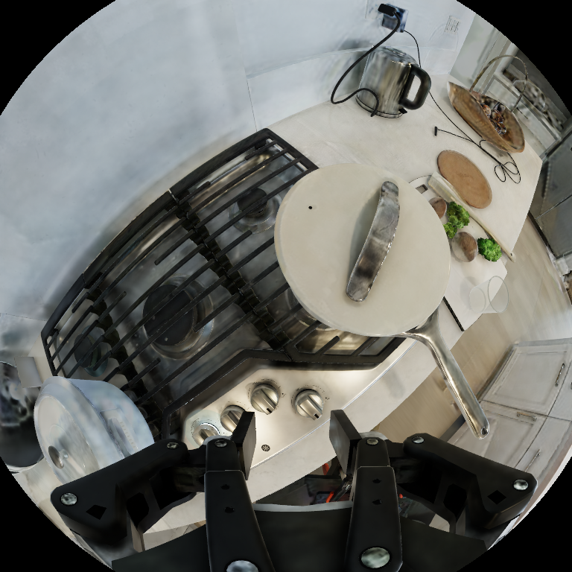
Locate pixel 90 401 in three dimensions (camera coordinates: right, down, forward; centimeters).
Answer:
(-26.4, 15.6, 20.1)

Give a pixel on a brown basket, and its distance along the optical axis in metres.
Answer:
[484, 129], 0.418 metres

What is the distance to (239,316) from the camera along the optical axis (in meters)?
0.391

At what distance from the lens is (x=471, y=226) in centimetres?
38.2

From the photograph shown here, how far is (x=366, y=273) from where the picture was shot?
0.197 metres

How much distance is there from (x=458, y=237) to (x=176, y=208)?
0.539 meters

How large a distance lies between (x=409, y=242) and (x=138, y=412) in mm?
458

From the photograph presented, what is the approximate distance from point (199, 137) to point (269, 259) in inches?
11.73

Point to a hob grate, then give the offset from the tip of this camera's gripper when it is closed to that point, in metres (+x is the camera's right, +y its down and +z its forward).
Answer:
(68, 301), offset (-0.489, -0.048, 0.230)

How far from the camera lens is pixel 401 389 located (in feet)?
1.093

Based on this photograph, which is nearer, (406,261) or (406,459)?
(406,459)

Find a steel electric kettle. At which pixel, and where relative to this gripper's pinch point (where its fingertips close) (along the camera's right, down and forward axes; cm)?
[387, 63], offset (23.0, -59.3, 19.4)

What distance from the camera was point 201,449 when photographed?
74 mm

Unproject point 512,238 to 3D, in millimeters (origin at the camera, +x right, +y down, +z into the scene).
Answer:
(595, -124, 382)

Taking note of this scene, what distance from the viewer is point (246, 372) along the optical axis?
0.341 metres

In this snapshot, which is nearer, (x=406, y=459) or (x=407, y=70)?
(x=406, y=459)

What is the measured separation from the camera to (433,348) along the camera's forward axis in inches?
8.04

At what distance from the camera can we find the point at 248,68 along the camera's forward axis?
30.7cm

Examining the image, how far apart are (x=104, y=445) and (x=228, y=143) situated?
603 mm

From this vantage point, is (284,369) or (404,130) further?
(404,130)
